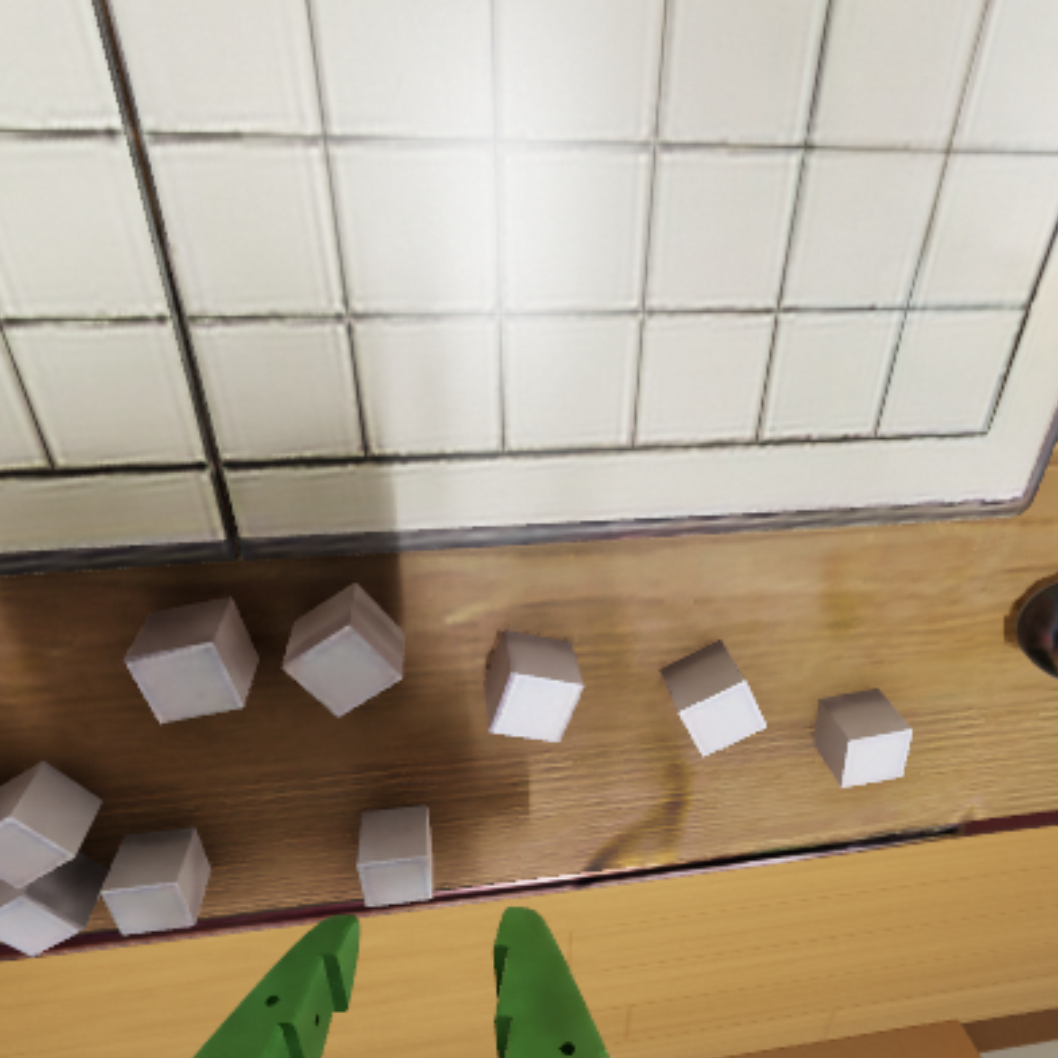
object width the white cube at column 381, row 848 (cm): 1
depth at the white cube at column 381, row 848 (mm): 115
